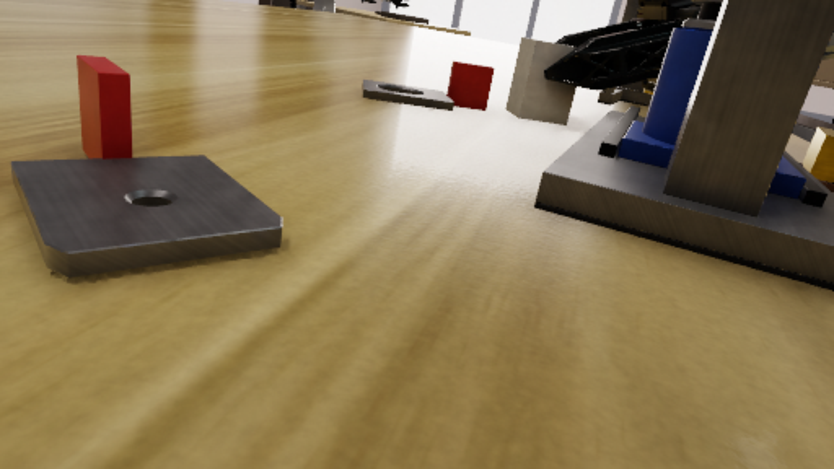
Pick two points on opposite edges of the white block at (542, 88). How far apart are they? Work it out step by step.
Physical size ~ 4.5 cm
Endpoints: (536, 120), (553, 42)
Size in pixels = sqrt((553 - 536)**2 + (120 - 42)**2) = 80 px
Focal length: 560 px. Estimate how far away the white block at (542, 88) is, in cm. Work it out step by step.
Depth = focal length * physical size / size in pixels = 560 * 4.5 / 80 = 31.5 cm
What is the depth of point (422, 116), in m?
0.30
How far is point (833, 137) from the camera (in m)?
0.28
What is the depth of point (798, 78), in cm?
14.8
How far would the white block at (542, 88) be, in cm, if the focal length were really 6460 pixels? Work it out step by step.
Depth = focal length * physical size / size in pixels = 6460 * 4.5 / 80 = 363.4 cm
